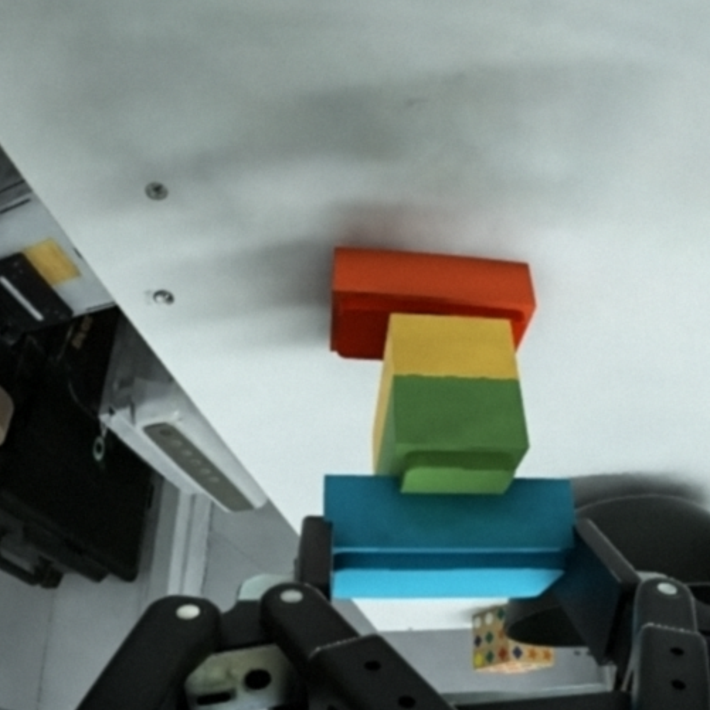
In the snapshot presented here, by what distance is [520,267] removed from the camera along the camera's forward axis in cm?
20.6

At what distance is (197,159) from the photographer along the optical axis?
177 mm

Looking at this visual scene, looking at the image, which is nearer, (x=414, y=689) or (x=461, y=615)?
(x=414, y=689)

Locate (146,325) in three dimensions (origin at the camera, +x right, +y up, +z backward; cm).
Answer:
(-8.0, 1.3, -23.9)

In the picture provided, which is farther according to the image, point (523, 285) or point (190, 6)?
point (523, 285)

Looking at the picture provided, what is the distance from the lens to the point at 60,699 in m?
1.163

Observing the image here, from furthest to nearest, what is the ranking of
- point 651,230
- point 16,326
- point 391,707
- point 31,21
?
point 16,326
point 651,230
point 31,21
point 391,707

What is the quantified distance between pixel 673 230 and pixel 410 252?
87mm

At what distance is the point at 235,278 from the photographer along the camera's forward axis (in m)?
0.219

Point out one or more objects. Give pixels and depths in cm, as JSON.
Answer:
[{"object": "green toy block", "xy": [483, 445], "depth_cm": 14.4}, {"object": "blue toy block", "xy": [489, 547], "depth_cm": 14.5}]

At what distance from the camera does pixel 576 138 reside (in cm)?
16.7

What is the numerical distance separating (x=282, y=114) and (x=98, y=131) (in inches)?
2.06

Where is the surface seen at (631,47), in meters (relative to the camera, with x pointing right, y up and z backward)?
(0.068, 0.081, -0.142)

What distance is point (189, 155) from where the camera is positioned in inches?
6.92

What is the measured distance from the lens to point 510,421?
0.485 feet

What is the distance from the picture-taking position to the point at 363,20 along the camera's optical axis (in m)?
0.143

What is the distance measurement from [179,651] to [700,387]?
0.827ft

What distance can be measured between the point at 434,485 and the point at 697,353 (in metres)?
0.157
